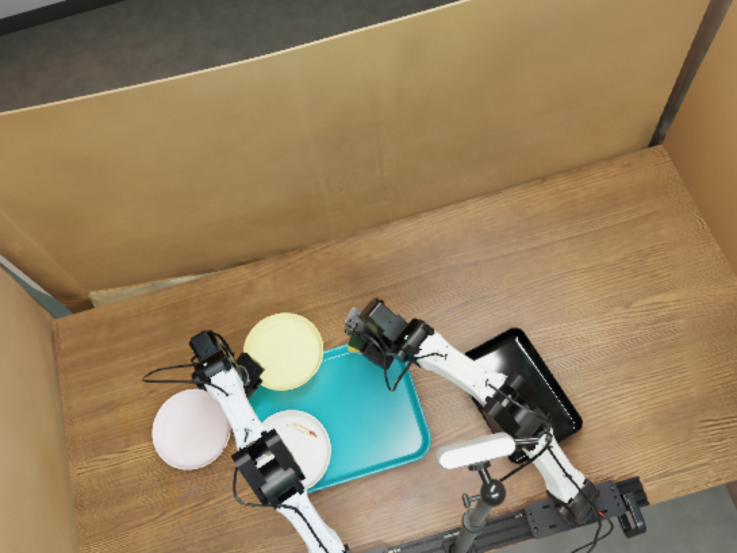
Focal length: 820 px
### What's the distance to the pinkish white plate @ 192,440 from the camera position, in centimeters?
190cm.

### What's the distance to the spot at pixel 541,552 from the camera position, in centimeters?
245cm.

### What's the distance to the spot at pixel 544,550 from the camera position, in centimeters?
245cm.

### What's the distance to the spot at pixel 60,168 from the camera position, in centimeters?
157cm.

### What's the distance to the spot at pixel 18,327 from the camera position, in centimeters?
185cm.

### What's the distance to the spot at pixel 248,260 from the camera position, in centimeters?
209cm.

